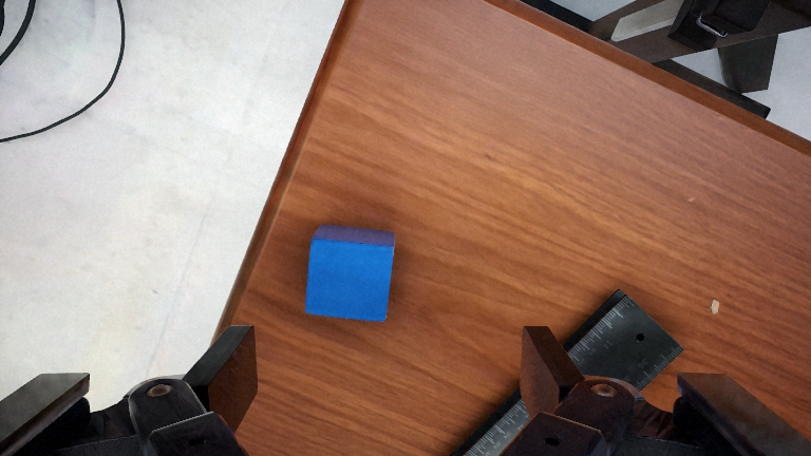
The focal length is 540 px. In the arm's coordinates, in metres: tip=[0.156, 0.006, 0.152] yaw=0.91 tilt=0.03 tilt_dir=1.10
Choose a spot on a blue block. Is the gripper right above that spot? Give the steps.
Blue block: at (358, 281)
Where the gripper would land: (389, 285)
Gap right in the image ≈ -0.011 m
Gap up in the image ≈ 0.011 m
Image right, in the arm's axes = (cos(yaw), sin(yaw)) = (cos(0.91), sin(0.91)) = (0.614, 0.790)
Image up, in the arm's axes = (-sin(yaw), cos(yaw)) = (-0.790, 0.614)
Move = gap right × image right + gap up × image up = -0.011 × (0.614, 0.790) + 0.011 × (-0.790, 0.614) = (-0.015, -0.002) m
New position = tip + move = (0.156, 0.006) + (-0.015, -0.002) = (0.141, 0.004) m
Length of the move = √((-0.015)² + (-0.002)²) = 0.015 m
Lined up (within 0.02 m)? 0.015 < 0.02, so yes
